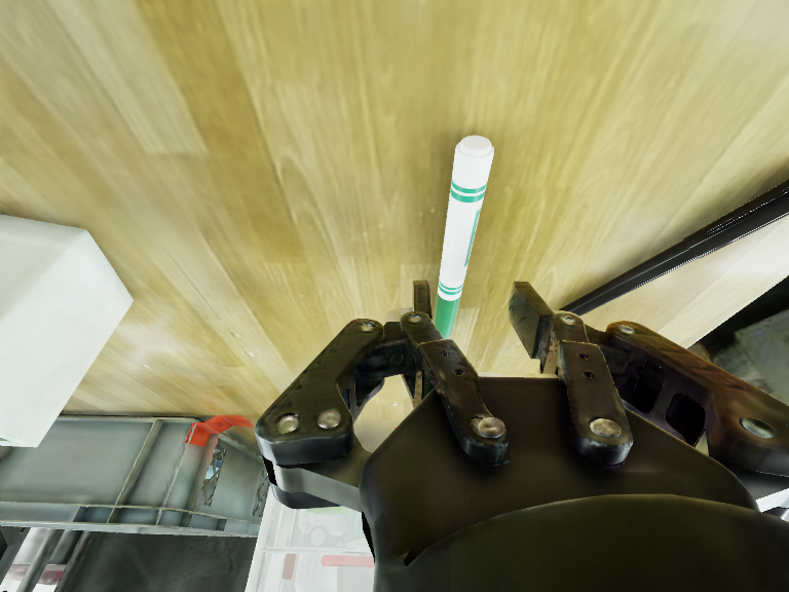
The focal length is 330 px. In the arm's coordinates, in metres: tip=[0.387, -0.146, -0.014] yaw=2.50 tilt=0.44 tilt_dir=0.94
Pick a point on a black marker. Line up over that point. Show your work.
Black marker: at (614, 288)
Spot straight below the gripper: (462, 277)
Error right in the image ≈ 0.089 m
Error up in the image ≈ -0.014 m
Image right, in the arm's axes = (cos(yaw), sin(yaw)) = (cos(2.50), sin(2.50)) = (-0.801, 0.598)
Image up, in the arm's axes = (-sin(yaw), cos(yaw)) = (-0.598, -0.801)
Move = error right · image right + error up · image up = 0.089 · (-0.801, 0.598) + (-0.014) · (-0.598, -0.801) = (-0.063, 0.064) m
New position = tip + move = (0.387, -0.146) + (-0.063, 0.064) = (0.324, -0.082) m
Distance to move = √((-0.063)² + 0.064²) = 0.090 m
Lined up before the move (within 0.02 m)? 0.090 ≥ 0.02, so no
